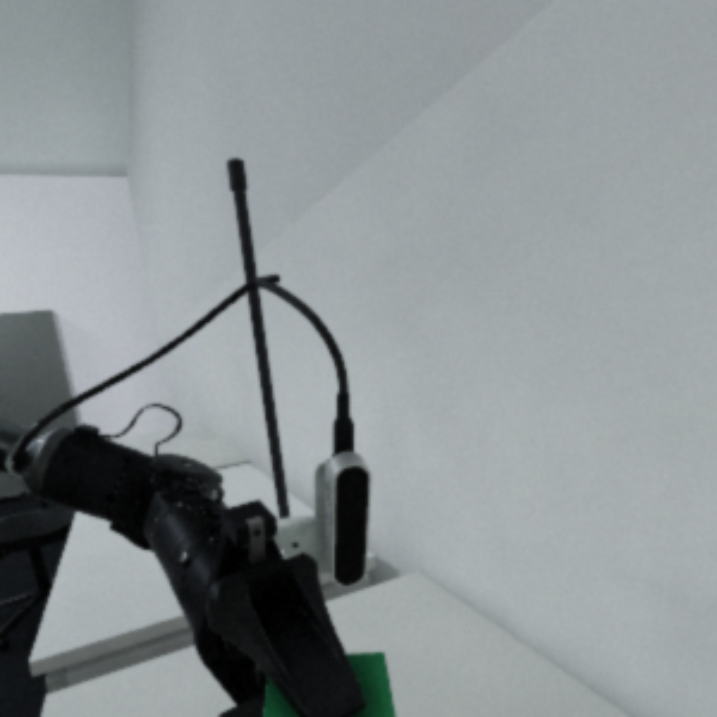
The z-distance from the camera to the spot at pixel (111, 589) is 809 mm.
Comparing how far the spot at pixel (154, 464) and the spot at pixel (307, 34) are from the camera, the farther is the spot at pixel (307, 34).
The depth at the spot at pixel (142, 624) is 678 mm.
In camera coordinates, the spot at pixel (139, 622) has a depth of 685 mm.
The spot at pixel (242, 5) sits 1300 mm from the camera.
The straight-line distance between the spot at pixel (307, 34) and the spot at pixel (352, 65) is 205 mm.
The camera is separated from the spot at pixel (352, 65) by 858 mm.
